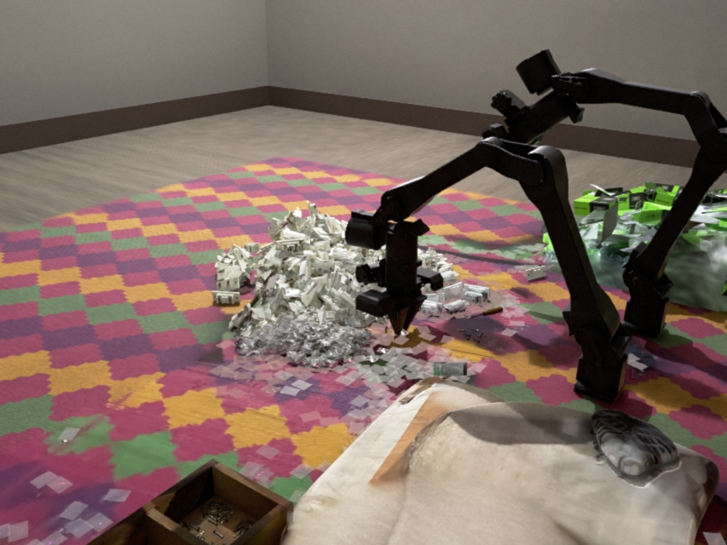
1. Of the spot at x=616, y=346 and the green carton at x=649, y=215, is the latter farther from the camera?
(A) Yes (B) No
A
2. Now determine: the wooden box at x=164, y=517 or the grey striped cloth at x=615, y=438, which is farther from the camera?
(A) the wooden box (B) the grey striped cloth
B
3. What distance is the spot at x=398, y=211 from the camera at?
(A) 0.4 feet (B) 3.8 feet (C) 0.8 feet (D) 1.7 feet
B
